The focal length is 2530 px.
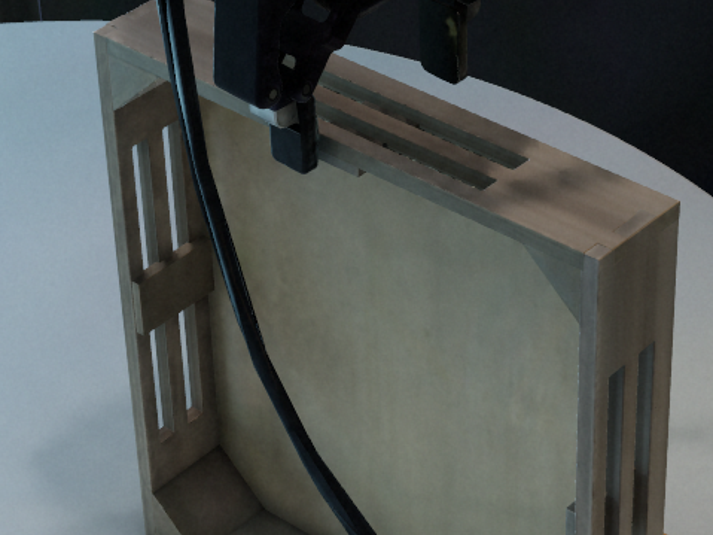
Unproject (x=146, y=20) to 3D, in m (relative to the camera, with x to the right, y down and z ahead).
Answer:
(-0.094, -0.110, 1.132)

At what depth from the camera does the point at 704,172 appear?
2795 millimetres

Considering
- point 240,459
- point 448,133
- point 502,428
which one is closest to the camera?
point 448,133

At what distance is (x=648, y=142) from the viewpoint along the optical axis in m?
2.699

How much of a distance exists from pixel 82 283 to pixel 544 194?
1.752ft

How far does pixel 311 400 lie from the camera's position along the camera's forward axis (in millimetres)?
1229

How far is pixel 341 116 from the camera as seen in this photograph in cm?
106.6

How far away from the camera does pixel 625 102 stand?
2641mm

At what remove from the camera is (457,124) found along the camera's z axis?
1.053m

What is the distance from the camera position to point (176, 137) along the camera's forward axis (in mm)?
1189

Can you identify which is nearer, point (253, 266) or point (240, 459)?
point (253, 266)

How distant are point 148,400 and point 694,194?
0.443 meters

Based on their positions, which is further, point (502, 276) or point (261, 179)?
point (261, 179)

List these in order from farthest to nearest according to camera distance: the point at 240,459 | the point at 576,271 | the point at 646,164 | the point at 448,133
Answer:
the point at 646,164 > the point at 240,459 > the point at 448,133 > the point at 576,271

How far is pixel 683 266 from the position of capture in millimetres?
1480

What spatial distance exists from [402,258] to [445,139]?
0.291 feet

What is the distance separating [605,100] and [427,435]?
1.476 meters

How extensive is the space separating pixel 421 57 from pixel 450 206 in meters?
0.114

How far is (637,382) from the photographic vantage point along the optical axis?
1048mm

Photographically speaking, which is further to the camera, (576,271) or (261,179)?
(261,179)

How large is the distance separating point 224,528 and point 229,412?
59 mm

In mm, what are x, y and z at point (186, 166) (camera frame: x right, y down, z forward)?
(-80, -48, 1198)

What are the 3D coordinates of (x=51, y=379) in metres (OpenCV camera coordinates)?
(-0.170, 0.062, 1.412)
